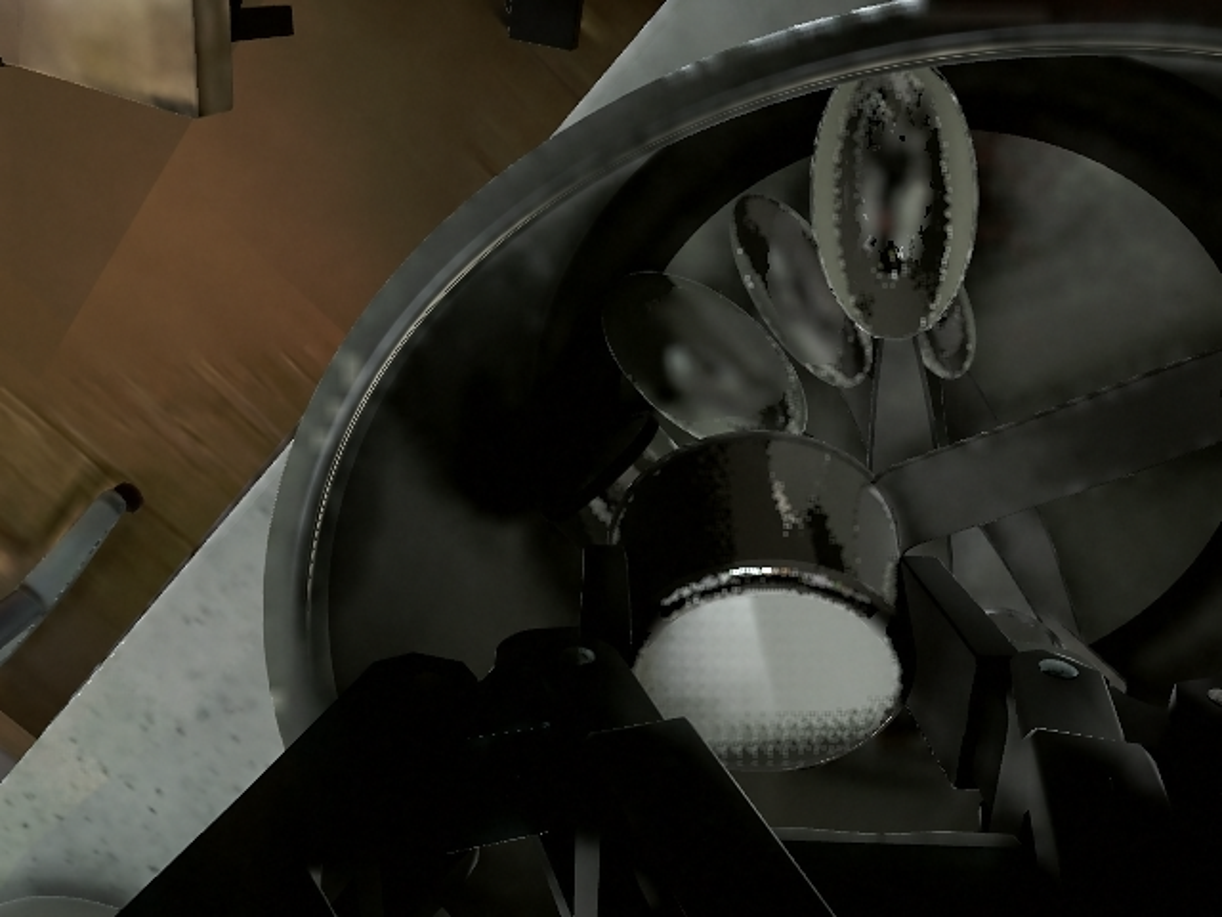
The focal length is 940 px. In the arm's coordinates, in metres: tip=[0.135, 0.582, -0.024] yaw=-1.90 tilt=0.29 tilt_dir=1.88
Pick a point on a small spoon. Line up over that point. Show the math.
Small spoon: pixel (841, 274)
Where the gripper would land: (774, 478)
Gap right in the picture ≈ 0.006 m
Gap up in the picture ≈ 0.050 m
Picture right, in the arm's axes = (cos(yaw), sin(yaw)) = (cos(-1.90), sin(-1.90)) = (-0.323, -0.946)
Picture up, in the arm's axes = (-sin(yaw), cos(yaw)) = (0.946, -0.323)
Move = gap right × picture right + gap up × picture up = 0.006 × (-0.323, -0.946) + 0.050 × (0.946, -0.323) = (0.045, -0.022) m
Target = tip + move = (0.135, 0.582) + (0.045, -0.022) = (0.180, 0.560) m
Length of the move = √(0.045² + (-0.022)²) = 0.050 m
Already lined up (within 0.02 m)? 0.050 ≥ 0.02, so no
